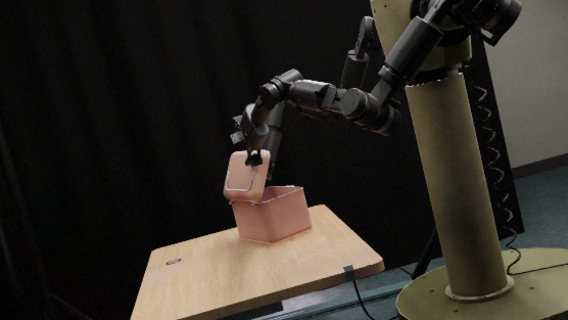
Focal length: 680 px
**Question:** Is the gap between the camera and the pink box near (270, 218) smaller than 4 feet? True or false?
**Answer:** False

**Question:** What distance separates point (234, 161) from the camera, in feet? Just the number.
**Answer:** 6.8

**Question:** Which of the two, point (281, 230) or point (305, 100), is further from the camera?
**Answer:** point (281, 230)

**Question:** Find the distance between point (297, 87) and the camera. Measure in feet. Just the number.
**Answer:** 5.2

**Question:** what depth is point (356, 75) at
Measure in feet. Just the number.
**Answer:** 7.4

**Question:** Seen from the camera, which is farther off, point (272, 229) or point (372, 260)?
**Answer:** point (272, 229)

